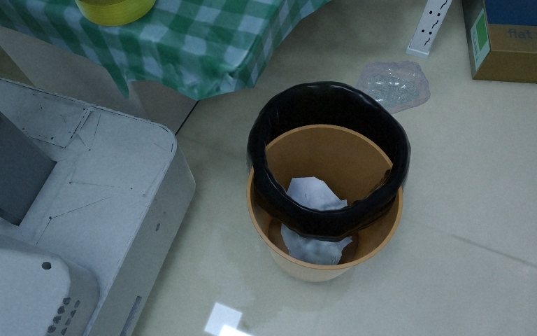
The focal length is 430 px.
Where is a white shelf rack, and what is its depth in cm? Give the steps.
Pixel: (430, 21)
Edge pixels: (418, 22), (438, 30)
Span in the image = √((438 - 418)² + (30 - 22)²) = 22 px
Physical span ≈ 5.0 cm
Distance from the camera = focal length · physical span / span in the image = 430 · 5.0 / 22 = 97.7 cm
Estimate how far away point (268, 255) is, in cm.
91.1
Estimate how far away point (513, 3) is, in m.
1.044
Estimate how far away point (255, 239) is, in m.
0.926
